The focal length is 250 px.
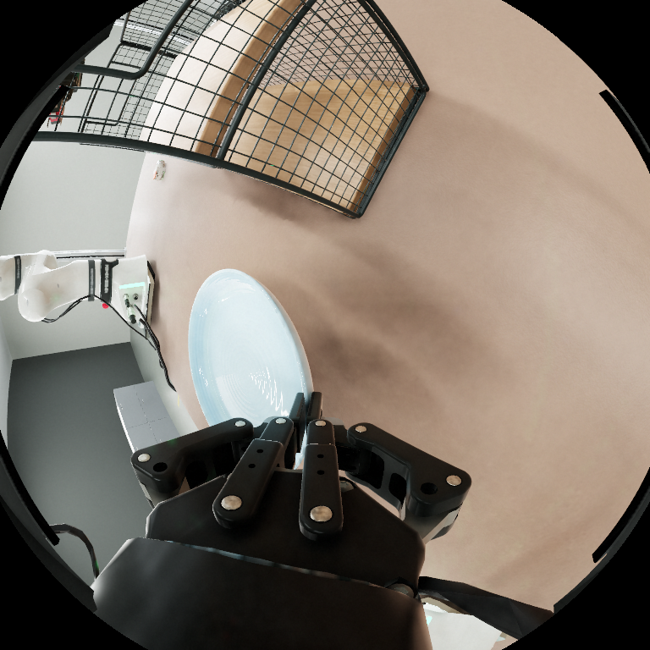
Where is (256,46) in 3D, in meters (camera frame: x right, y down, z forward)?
(-0.034, -0.141, 0.069)

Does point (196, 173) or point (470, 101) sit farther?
point (196, 173)

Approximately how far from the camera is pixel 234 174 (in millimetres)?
337

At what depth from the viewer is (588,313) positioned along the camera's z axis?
0.371 feet

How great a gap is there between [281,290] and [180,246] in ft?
1.143

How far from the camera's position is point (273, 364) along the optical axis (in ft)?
0.623

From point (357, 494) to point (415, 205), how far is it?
0.676ft

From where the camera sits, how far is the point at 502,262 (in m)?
0.153

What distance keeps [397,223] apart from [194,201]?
43.2 centimetres

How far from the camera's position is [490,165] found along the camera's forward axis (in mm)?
143

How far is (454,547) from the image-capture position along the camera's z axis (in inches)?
7.16

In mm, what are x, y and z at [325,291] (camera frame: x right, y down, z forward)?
(0, -34, 255)

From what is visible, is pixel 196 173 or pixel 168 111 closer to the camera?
pixel 168 111

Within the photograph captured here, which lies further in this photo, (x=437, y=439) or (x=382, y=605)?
(x=437, y=439)

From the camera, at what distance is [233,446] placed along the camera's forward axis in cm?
10.4

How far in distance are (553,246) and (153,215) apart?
91.7 centimetres

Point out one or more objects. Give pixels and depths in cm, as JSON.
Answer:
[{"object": "black wire shelf", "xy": [321, 156], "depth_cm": 21.8}]

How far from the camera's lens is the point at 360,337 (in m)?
0.236
